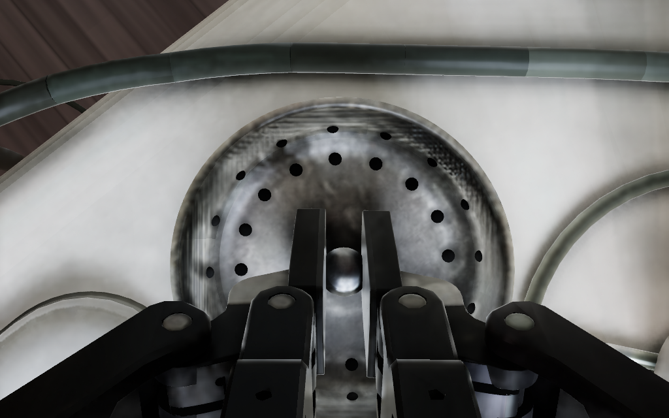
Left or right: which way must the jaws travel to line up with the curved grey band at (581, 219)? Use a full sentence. In the photo, the curved grey band at (581, 219) is found to the right of the gripper.
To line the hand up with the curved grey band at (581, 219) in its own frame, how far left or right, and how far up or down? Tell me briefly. Move 0.071 m right and 0.010 m down.
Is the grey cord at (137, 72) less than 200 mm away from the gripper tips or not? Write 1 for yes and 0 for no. 1
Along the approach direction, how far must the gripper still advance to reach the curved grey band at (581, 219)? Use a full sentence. In the pointing direction, the distance still to close between the jaws and the curved grey band at (581, 219) is 0.035 m.
